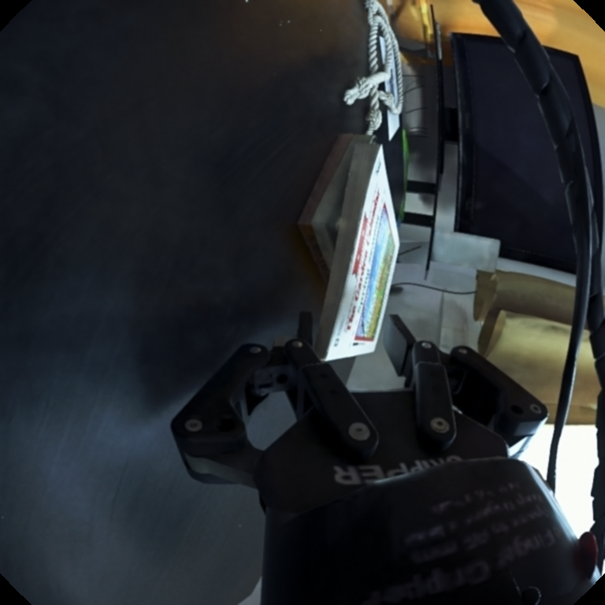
**Question:** what depth is the whitish rectangular box at (473,253) at
(in cm)
**Answer:** About 71.6 cm

**Question:** Not the pixel distance, the real one: how far is the spot at pixel (102,198) from the cream rope at (361,87) (cm)?
**Answer:** About 24.0 cm

**Question:** Find the depth of the cream rope at (361,87). (in cm)
**Answer:** About 19.7 cm

